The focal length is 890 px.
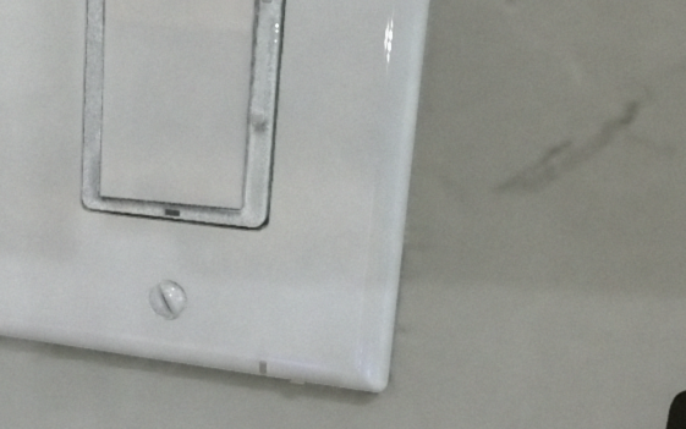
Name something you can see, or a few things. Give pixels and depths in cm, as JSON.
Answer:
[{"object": "light switch rocker", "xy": [207, 32], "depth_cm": 14.6}]

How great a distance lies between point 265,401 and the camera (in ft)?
0.553

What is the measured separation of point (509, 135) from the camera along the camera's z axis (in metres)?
0.155

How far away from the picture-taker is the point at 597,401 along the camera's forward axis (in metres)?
0.164

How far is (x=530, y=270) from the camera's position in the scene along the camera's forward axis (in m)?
0.160

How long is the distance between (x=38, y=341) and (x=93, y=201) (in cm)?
3.5

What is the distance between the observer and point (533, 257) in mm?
159

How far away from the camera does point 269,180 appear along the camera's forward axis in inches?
6.08

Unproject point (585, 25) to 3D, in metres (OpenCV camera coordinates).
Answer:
(0.038, -0.030, 0.150)

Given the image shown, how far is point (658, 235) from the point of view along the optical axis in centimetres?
15.7

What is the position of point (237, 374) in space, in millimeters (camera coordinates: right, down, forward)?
(-20, 30, 168)

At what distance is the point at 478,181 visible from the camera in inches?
6.18
